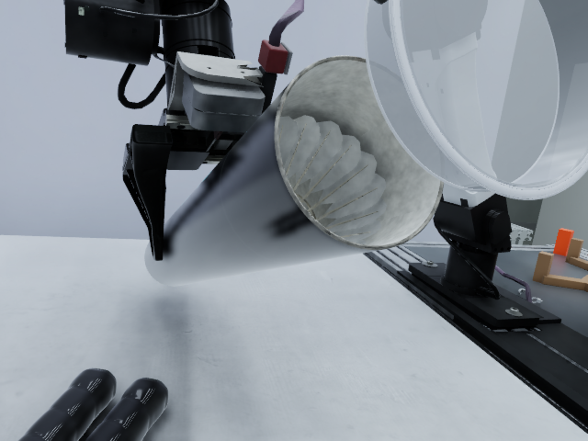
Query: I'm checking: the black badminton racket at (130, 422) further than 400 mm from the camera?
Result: No
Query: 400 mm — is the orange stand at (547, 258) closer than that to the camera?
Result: No
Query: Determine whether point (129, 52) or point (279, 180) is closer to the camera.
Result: Point (279, 180)
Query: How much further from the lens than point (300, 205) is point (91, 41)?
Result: 174 mm
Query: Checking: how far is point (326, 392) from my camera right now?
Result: 355 mm
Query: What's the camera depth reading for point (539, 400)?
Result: 378 mm
